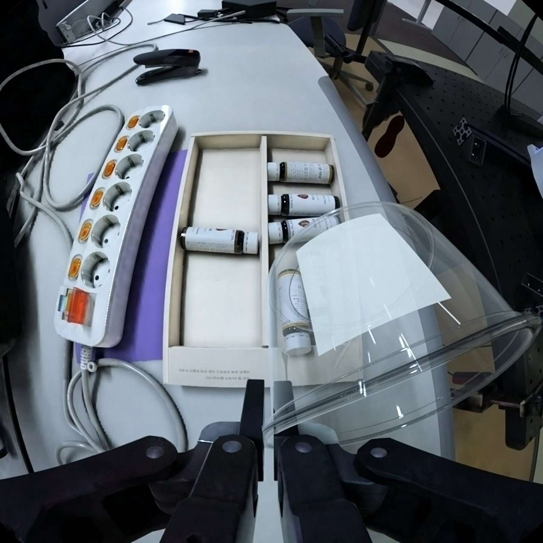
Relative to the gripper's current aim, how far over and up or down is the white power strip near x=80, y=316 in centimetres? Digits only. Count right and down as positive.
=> [-18.1, -0.4]
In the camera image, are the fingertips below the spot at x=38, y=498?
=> no
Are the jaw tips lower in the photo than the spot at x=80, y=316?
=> yes
